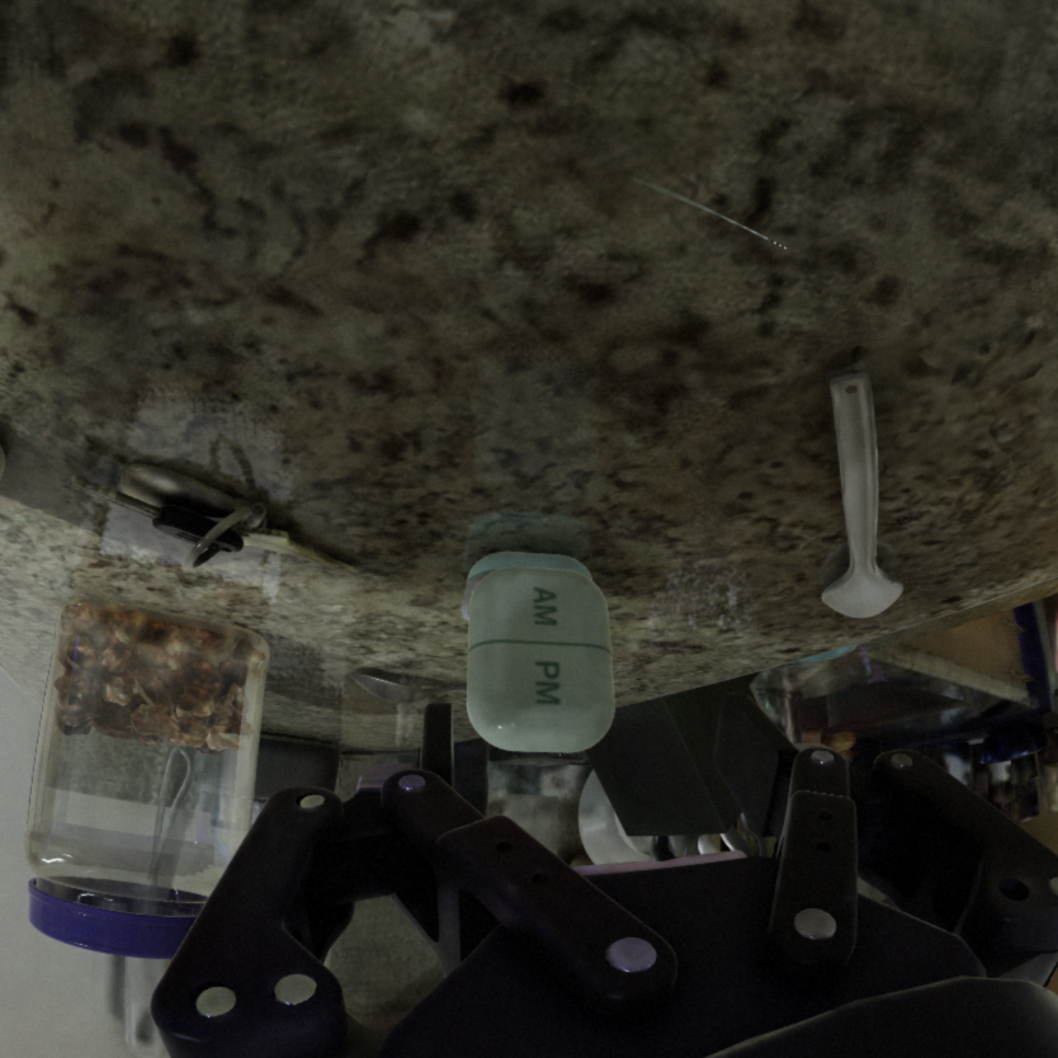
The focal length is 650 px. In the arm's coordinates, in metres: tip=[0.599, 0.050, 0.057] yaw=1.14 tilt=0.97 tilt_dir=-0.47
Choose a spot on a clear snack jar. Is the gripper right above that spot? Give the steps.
Clear snack jar: pixel (124, 757)
Going straight down, the gripper lands at: (579, 503)
Offset right in the image ≈ -0.187 m
Offset up in the image ≈ -0.107 m
Image right, in the arm's axes = (cos(yaw), sin(yaw)) = (cos(1.14), sin(1.14)) = (0.418, 0.909)
Image up, in the arm's axes = (-sin(yaw), cos(yaw)) = (-0.909, 0.418)
Move = offset right × image right + offset up × image up = -0.187 × (0.418, 0.909) + (-0.107) × (-0.909, 0.418) = (0.019, -0.215) m
Target = tip + move = (0.599, 0.050) + (0.019, -0.215) = (0.618, -0.165) m
Distance to move = √(0.019² + (-0.215)²) = 0.216 m
Lined up (within 0.02 m)? 0.216 ≥ 0.02, so no
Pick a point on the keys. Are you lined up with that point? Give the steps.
Keys: pixel (141, 491)
Going straight down, the gripper lands at: (579, 503)
Offset right in the image ≈ -0.133 m
Offset up in the image ≈ 0.010 m
Image right, in the arm's axes = (cos(yaw), sin(yaw)) = (cos(1.14), sin(1.14)) = (0.418, 0.909)
Image up, in the arm's axes = (-sin(yaw), cos(yaw)) = (-0.909, 0.418)
Move = offset right × image right + offset up × image up = -0.133 × (0.418, 0.909) + 0.010 × (-0.909, 0.418) = (-0.065, -0.117) m
Target = tip + move = (0.599, 0.050) + (-0.065, -0.117) = (0.534, -0.067) m
Distance to move = √((-0.065)² + (-0.117)²) = 0.134 m
Lined up (within 0.02 m)? 0.134 ≥ 0.02, so no
